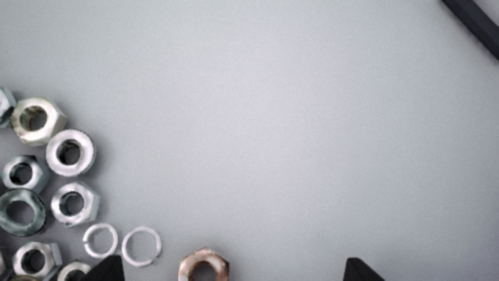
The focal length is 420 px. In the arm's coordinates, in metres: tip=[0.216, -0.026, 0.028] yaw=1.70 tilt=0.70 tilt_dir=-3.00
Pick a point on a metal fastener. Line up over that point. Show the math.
Metal fastener: at (53, 150)
Where the gripper would land: (235, 264)
Gap right in the image ≈ -0.061 m
Gap up in the image ≈ 0.036 m
Image right, in the arm's axes = (cos(yaw), sin(yaw)) = (cos(1.70), sin(1.70)) = (-0.129, 0.992)
Image up, in the arm's axes = (-sin(yaw), cos(yaw)) = (-0.992, -0.129)
Move = gap right × image right + gap up × image up = -0.061 × (-0.129, 0.992) + 0.036 × (-0.992, -0.129) = (-0.028, -0.065) m
Target = tip + move = (0.216, -0.026) + (-0.028, -0.065) = (0.188, -0.091) m
Length of the move = √((-0.028)² + (-0.065)²) = 0.071 m
Lined up to begin with (within 0.02 m)? 0.071 ≥ 0.02, so no
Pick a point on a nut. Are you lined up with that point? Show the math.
Nut: at (21, 261)
Where the gripper would land: (235, 264)
Gap right in the image ≈ -0.067 m
Gap up in the image ≈ 0.001 m
Image right, in the arm's axes = (cos(yaw), sin(yaw)) = (cos(1.70), sin(1.70)) = (-0.129, 0.992)
Image up, in the arm's axes = (-sin(yaw), cos(yaw)) = (-0.992, -0.129)
Move = gap right × image right + gap up × image up = -0.067 × (-0.129, 0.992) + 0.001 × (-0.992, -0.129) = (0.008, -0.067) m
Target = tip + move = (0.216, -0.026) + (0.008, -0.067) = (0.224, -0.093) m
Length of the move = √(0.008² + (-0.067)²) = 0.067 m
Lined up (within 0.02 m)? 0.067 ≥ 0.02, so no
